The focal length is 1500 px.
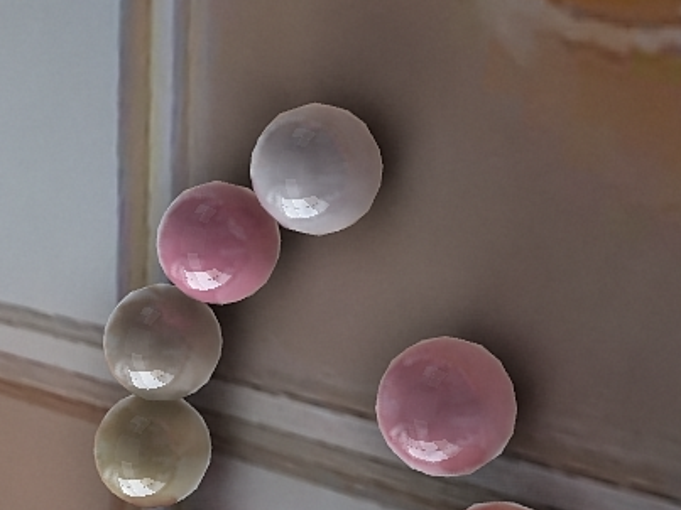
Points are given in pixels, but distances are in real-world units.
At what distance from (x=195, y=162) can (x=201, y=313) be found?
0.01m

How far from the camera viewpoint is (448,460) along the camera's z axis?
9.8cm

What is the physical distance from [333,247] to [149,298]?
0.01 metres

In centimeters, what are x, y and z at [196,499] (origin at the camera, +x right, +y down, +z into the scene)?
(-1.2, 2.0, 12.5)

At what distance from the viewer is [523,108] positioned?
0.331 ft

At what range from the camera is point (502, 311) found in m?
0.10

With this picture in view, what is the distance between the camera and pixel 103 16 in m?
0.13

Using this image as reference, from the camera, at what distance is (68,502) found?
135mm

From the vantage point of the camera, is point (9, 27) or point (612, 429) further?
point (9, 27)

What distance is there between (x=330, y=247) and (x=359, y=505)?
0.02 meters

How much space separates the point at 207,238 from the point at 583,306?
1.09 inches

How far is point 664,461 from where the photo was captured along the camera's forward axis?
97 mm

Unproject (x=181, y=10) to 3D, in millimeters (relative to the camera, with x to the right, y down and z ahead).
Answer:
(-13, -20, 121)

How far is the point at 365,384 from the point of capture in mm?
112

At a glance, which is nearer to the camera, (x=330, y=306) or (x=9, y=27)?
(x=330, y=306)

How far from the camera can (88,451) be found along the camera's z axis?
0.436 feet
